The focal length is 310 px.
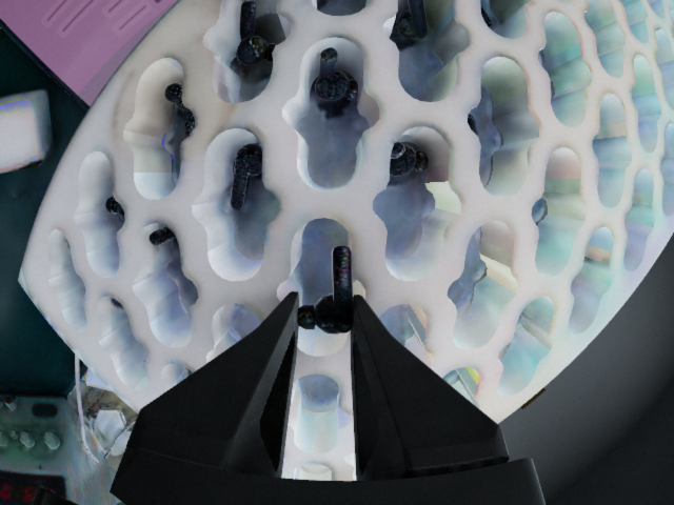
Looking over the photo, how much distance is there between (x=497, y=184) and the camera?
0.126 metres

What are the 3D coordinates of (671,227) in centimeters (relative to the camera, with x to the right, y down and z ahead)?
(20.7, -1.5, 11.0)

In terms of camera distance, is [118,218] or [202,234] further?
[118,218]

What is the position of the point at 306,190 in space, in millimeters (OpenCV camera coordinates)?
(-10, -22, 106)

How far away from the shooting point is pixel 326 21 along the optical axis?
89 mm

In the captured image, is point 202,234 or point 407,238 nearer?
point 202,234

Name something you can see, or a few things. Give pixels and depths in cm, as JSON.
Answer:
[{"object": "black earbud", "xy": [338, 307], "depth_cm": 10.5}]

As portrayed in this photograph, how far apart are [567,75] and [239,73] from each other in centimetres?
16.4

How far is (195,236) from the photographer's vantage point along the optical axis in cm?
11.0

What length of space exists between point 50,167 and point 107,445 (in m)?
0.407

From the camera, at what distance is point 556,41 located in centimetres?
10.2

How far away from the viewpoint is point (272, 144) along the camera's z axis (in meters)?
0.102

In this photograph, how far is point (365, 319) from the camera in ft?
0.295

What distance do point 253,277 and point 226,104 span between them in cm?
6.5

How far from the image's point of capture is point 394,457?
1.75 inches

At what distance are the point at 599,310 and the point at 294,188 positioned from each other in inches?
6.52

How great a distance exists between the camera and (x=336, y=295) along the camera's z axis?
106mm
